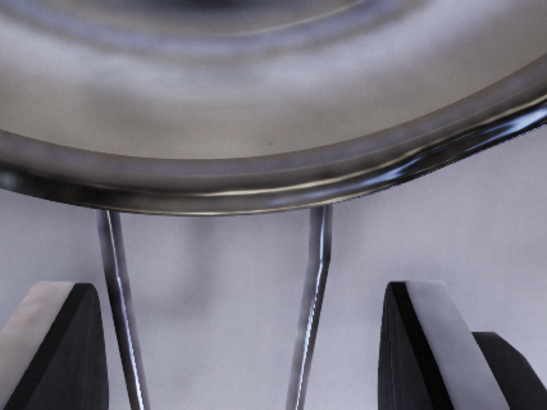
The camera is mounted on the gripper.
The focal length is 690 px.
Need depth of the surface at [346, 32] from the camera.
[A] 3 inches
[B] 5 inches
[A] 3 inches
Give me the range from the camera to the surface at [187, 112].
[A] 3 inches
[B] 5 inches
[A] 3 inches
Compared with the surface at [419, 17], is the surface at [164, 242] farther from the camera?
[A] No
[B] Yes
[B] Yes
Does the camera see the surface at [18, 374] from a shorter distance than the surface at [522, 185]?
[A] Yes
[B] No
[A] Yes
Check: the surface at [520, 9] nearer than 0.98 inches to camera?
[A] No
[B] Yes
[A] No
